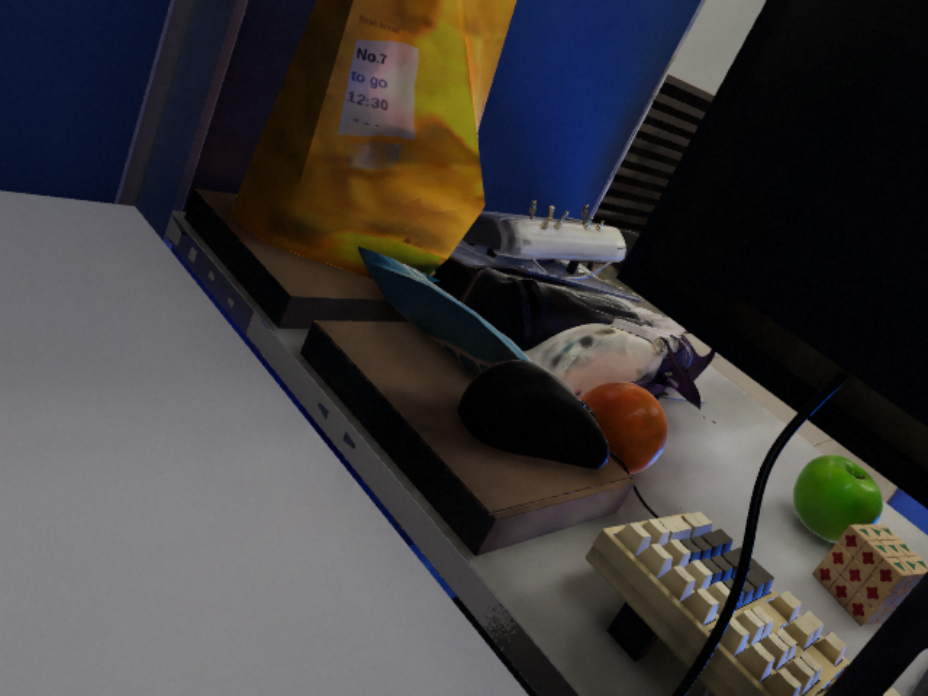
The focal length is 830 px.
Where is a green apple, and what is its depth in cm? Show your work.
Pixel: (821, 498)
Edge pixels: (796, 513), (872, 478)
Size in pixels = √((872 - 796)² + (513 - 478)²) = 84 px
Physical size ≈ 7.7 cm
Depth = focal length · physical size / size in pixels = 830 · 7.7 / 84 = 76.1 cm
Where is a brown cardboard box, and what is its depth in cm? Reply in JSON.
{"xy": [480, 490], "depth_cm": 53.4}
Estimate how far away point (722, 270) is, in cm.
52.4
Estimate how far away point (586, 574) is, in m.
0.566
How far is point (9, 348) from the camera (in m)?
0.496
